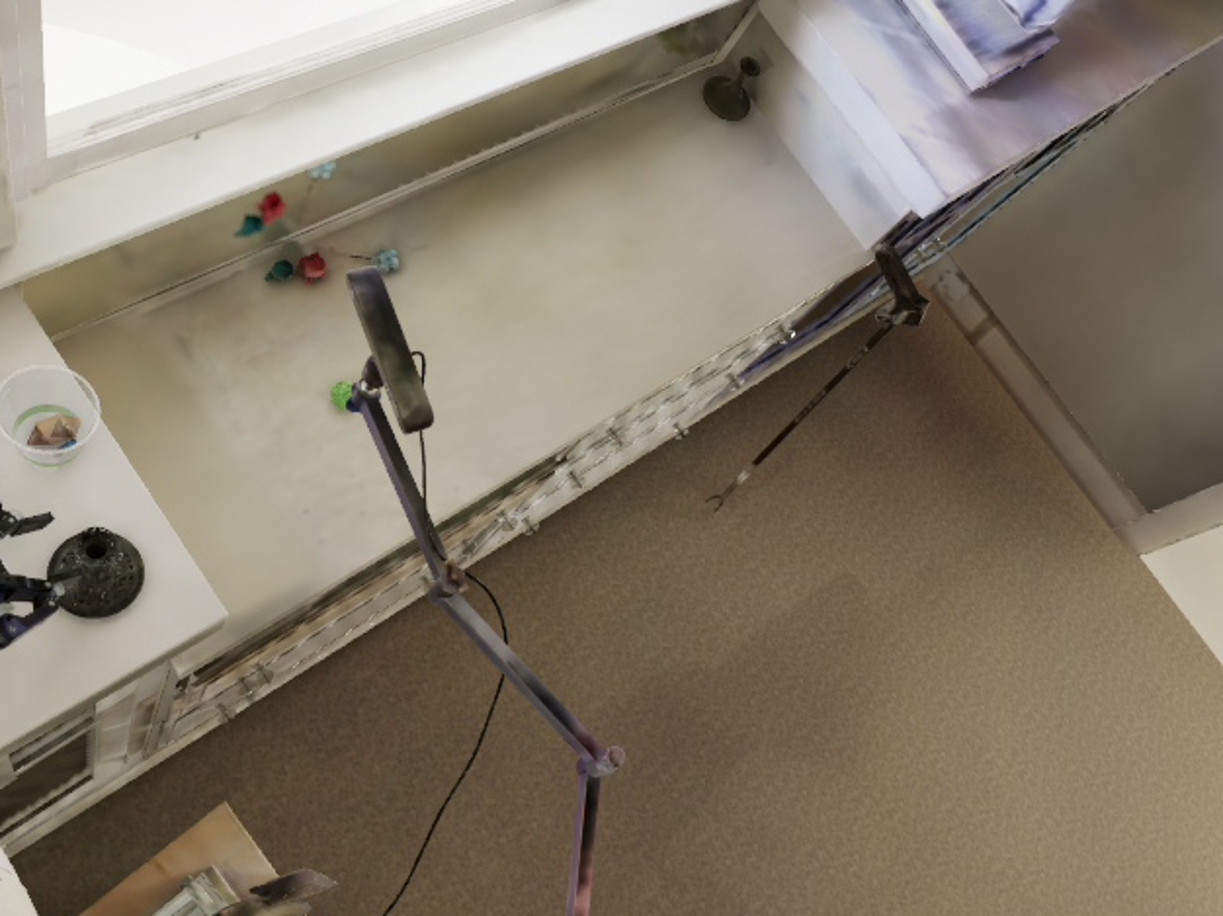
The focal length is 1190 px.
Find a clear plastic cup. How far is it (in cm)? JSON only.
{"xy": [40, 389], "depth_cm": 120.6}
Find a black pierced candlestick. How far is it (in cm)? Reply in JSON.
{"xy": [96, 547], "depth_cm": 118.2}
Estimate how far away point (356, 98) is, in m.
1.469
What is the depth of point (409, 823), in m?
2.310
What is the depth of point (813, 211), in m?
2.076
